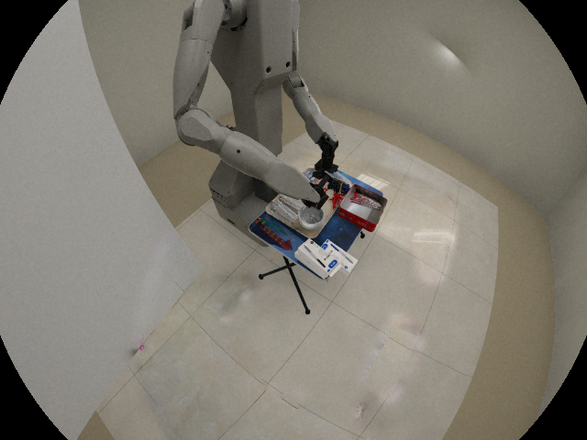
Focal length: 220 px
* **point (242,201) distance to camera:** 135.4 cm
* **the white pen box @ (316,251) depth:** 79.7 cm
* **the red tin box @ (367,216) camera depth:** 98.9 cm
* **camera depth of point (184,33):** 42.4 cm
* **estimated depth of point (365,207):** 102.4 cm
